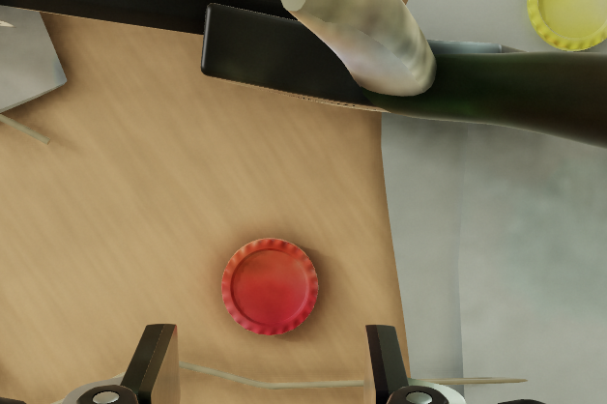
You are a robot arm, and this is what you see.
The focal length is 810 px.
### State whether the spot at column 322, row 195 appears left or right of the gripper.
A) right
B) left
A

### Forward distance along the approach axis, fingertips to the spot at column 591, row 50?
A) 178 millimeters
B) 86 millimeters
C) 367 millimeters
B

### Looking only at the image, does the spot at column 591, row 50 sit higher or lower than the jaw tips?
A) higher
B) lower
A

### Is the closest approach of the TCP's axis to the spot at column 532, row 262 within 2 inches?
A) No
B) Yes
A

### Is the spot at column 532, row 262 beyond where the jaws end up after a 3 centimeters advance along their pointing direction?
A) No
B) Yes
B

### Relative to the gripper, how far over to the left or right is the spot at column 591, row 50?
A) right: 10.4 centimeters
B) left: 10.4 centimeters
A

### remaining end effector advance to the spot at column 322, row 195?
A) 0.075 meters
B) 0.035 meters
A

